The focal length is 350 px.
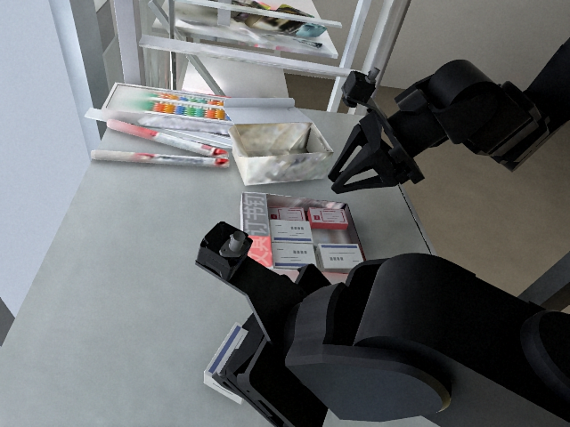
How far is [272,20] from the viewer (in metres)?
0.99

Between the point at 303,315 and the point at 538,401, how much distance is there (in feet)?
0.38

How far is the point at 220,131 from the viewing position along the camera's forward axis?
0.62 meters

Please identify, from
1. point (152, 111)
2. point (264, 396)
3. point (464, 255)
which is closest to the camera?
point (264, 396)

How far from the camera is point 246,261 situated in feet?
0.78

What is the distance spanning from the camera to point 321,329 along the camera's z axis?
197mm

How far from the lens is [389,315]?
0.17 m

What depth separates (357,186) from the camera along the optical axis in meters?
0.45

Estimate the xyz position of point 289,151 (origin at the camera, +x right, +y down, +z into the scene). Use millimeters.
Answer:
(7, -109, 626)

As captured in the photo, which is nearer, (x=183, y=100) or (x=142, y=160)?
(x=142, y=160)

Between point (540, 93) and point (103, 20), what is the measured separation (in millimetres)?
1110

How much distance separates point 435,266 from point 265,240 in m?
0.27

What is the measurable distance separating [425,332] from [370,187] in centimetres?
30.8

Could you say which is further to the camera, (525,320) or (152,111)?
(152,111)

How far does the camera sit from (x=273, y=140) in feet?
1.99

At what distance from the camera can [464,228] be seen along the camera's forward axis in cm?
198.6

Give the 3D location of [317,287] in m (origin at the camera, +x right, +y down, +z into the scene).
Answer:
(0.025, 0.056, 0.269)
